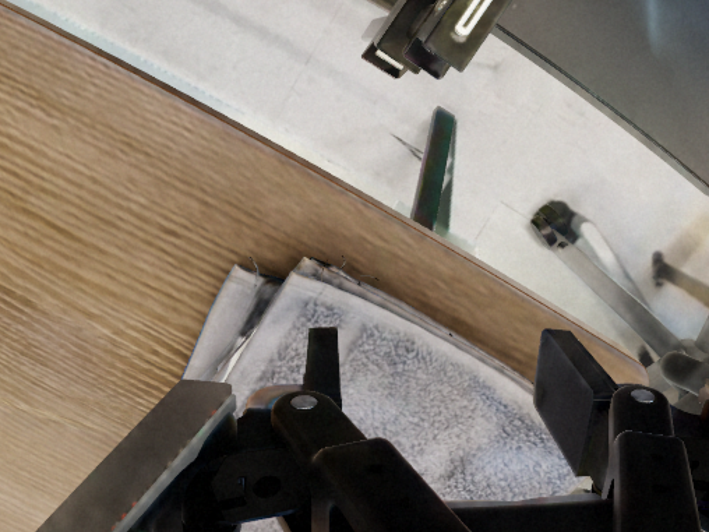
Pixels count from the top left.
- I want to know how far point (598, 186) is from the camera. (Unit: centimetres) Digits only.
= 103.2
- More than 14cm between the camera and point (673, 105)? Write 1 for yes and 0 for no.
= 1
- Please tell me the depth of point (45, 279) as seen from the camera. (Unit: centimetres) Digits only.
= 26.7
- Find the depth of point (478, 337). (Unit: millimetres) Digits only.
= 297
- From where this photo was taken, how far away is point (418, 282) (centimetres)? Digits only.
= 28.5
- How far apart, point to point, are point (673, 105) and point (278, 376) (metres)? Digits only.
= 0.202
